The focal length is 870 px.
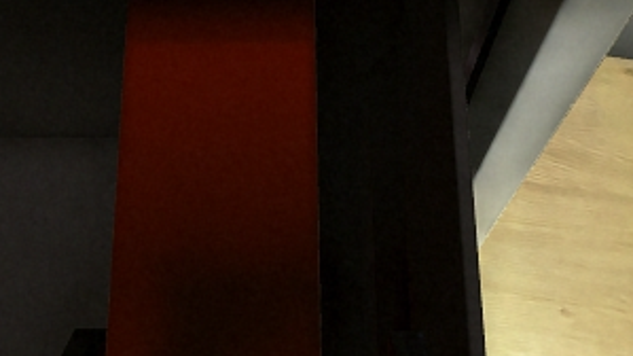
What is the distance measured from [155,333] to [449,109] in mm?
87

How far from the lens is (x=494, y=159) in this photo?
0.247m

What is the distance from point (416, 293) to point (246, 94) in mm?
148

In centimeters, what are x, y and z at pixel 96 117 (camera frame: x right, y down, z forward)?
(-10.6, -2.9, 41.9)

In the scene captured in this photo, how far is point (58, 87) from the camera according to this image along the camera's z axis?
392 millimetres

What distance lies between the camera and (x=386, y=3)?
336 mm

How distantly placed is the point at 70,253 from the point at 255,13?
0.870ft

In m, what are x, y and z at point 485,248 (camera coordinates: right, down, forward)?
(0.156, 0.066, 0.805)

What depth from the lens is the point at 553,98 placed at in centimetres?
21.3

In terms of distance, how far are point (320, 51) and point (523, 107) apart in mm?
162

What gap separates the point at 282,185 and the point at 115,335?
43 mm

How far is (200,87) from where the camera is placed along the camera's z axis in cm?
17.7

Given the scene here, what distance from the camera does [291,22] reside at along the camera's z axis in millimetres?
183

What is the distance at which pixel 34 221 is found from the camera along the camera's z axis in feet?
1.384

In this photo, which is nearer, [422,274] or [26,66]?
[422,274]

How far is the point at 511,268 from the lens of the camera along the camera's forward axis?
798 mm

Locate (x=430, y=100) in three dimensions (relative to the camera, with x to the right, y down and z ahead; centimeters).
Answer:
(3.0, -2.0, 23.5)

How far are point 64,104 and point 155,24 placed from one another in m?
0.240

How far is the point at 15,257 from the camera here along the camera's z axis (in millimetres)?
415
